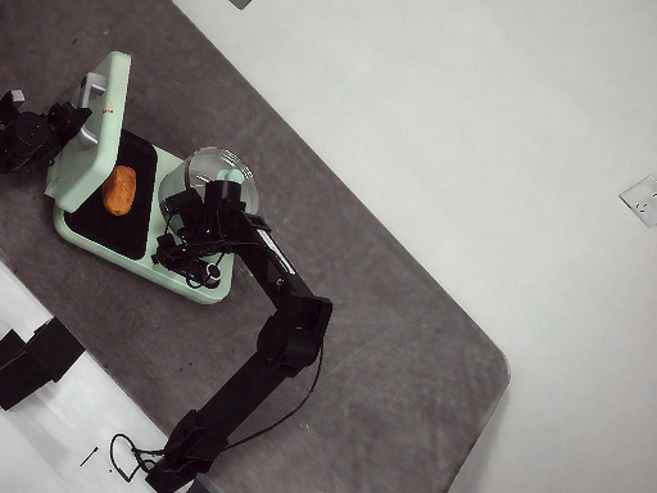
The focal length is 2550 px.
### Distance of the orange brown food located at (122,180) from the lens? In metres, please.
4.43 metres

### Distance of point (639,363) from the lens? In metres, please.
4.89 metres

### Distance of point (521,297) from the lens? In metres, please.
4.92 metres

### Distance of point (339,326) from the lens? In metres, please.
4.75 metres

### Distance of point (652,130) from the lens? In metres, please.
4.57 metres

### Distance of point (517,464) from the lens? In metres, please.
5.18 metres

